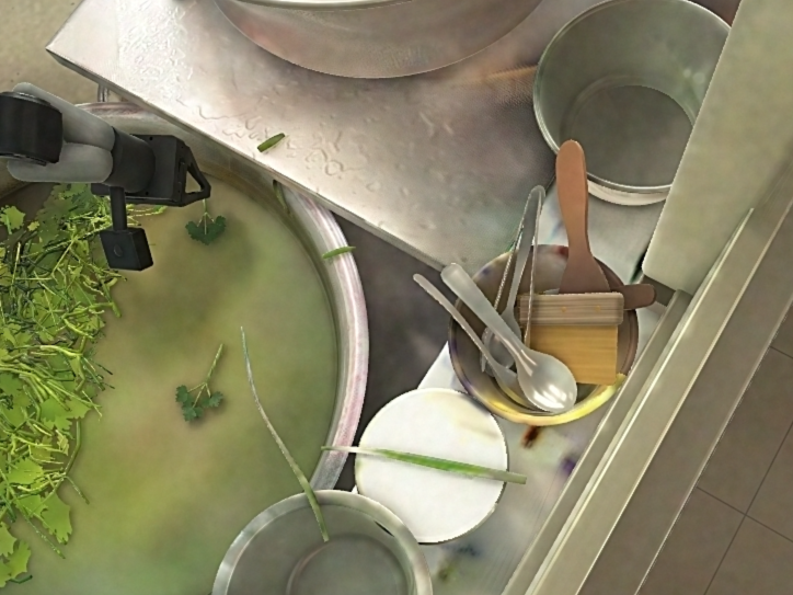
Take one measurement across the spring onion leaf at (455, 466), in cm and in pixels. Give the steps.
Physical size ≈ 17.5 cm
Endpoints: (334, 445), (526, 479)
Size in pixels = √((526 - 334)² + (479 - 445)²) = 195 px
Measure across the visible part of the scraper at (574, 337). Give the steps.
Physical size ≈ 7.3 cm
Endpoints: (572, 374), (578, 293)
Size in pixels = √((578 - 572)² + (374 - 293)²) = 81 px
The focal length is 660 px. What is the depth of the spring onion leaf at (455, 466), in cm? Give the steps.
Distance = focal length · physical size / size in pixels = 660 · 17.5 / 195 = 59.2 cm
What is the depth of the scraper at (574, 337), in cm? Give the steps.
Distance = focal length · physical size / size in pixels = 660 · 7.3 / 81 = 59.5 cm
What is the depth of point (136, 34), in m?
0.771
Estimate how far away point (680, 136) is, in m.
0.704
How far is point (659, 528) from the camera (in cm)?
53.6
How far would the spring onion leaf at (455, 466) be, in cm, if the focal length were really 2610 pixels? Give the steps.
Distance = focal length · physical size / size in pixels = 2610 · 17.5 / 195 = 234.2 cm
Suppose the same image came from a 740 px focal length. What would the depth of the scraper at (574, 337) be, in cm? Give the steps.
Distance = focal length · physical size / size in pixels = 740 · 7.3 / 81 = 66.7 cm
